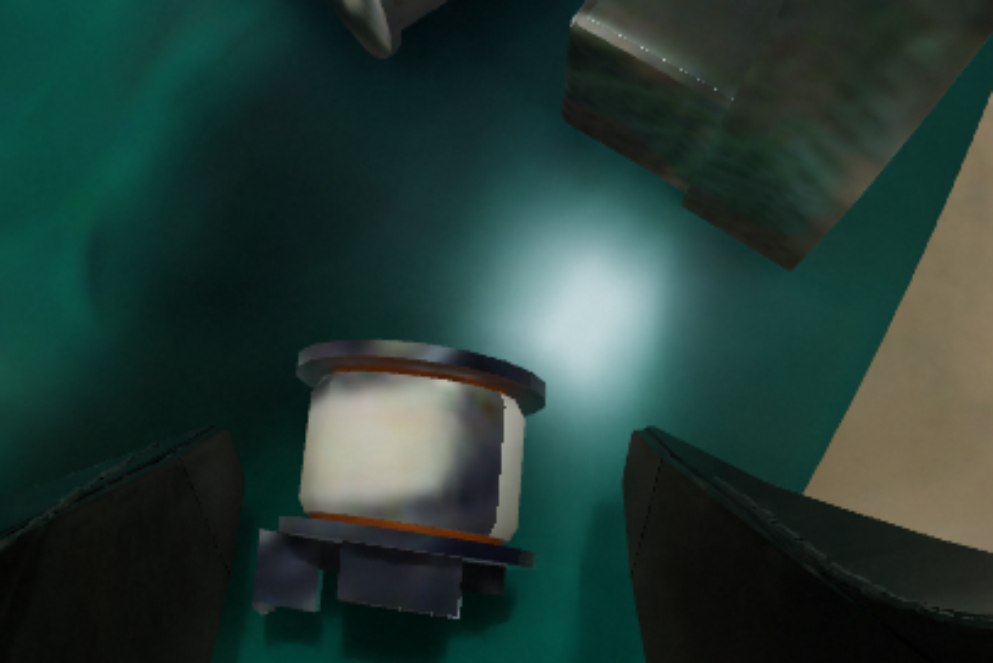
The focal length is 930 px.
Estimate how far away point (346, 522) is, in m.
0.104
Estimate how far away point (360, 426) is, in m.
0.106
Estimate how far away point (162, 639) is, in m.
0.086
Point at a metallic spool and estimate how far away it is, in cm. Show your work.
Pixel: (412, 417)
Opposite edges: (392, 608), (408, 343)
Size in the image = √((408 − 392)² + (608 − 343)²) = 265 px
Real size ≈ 3.0 cm
Depth = focal length × real size / size in the image = 930 × 3.0 / 265 = 10.5 cm
